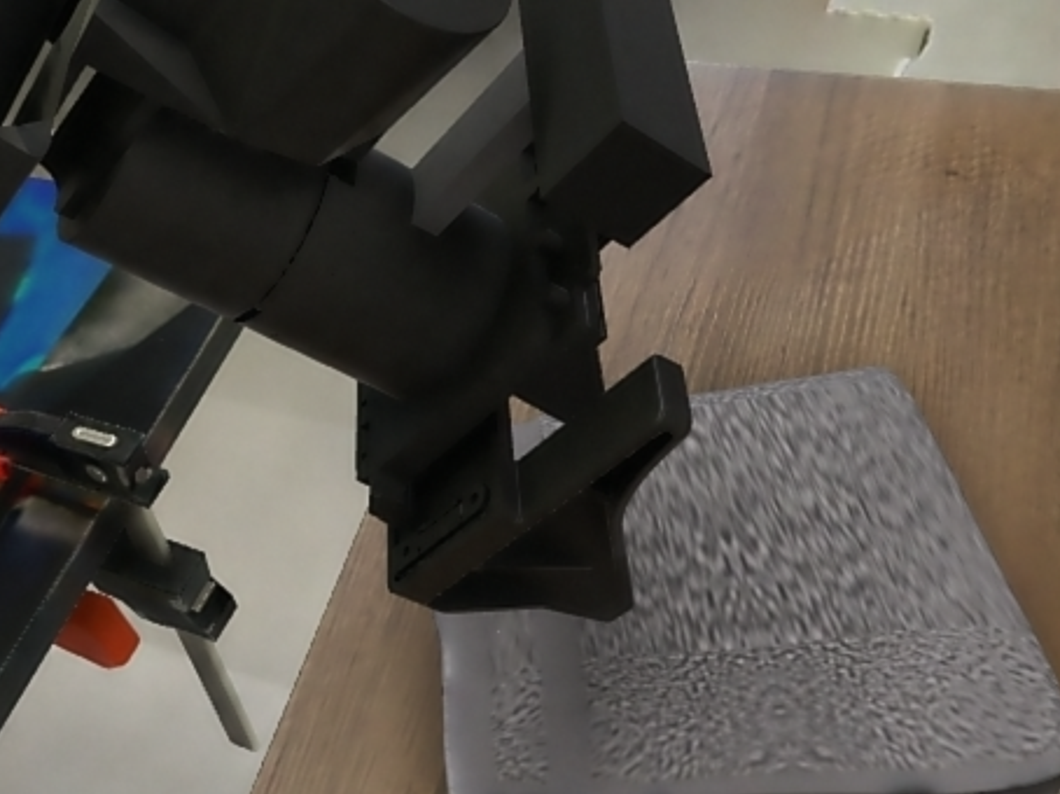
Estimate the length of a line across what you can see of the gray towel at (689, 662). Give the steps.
Physical size: about 19.7 cm
Edge pixels: (443, 747), (994, 558)
Size in pixels = sqrt((994 - 443)^2 + (747 - 558)^2) = 583 px
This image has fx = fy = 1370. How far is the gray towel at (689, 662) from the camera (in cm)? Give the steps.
Depth = focal length * physical size / size in pixels = 1370 * 19.7 / 583 = 46.3 cm
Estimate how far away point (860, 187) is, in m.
0.62
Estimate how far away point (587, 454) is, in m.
0.33
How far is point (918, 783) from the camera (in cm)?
41.6
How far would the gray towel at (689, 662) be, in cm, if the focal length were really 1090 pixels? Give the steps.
Depth = focal length * physical size / size in pixels = 1090 * 19.7 / 583 = 36.8 cm
